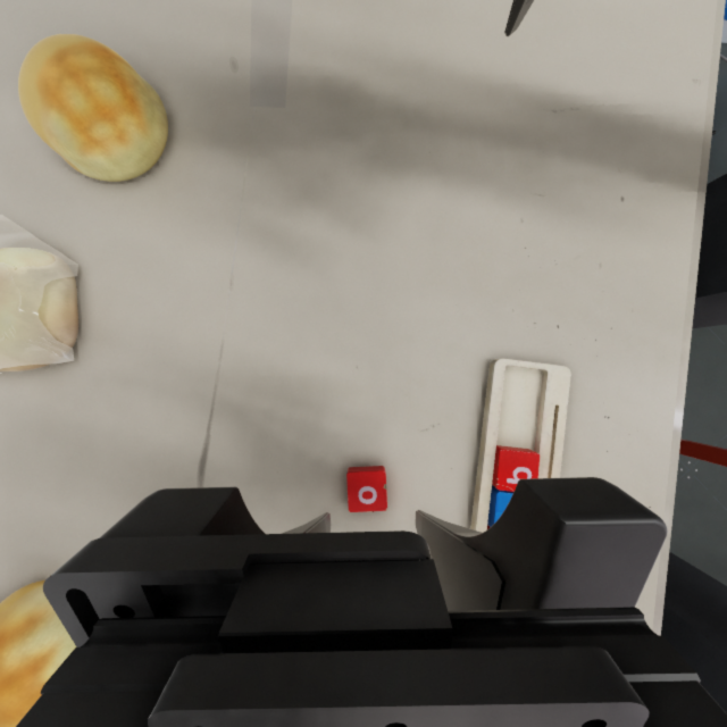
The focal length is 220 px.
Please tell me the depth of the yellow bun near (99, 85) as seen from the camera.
0.157 m.
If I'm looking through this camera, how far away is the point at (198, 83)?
0.192 m from the camera.
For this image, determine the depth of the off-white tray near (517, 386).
0.178 m, roughly.
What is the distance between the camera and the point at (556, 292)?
It's about 0.183 m away.
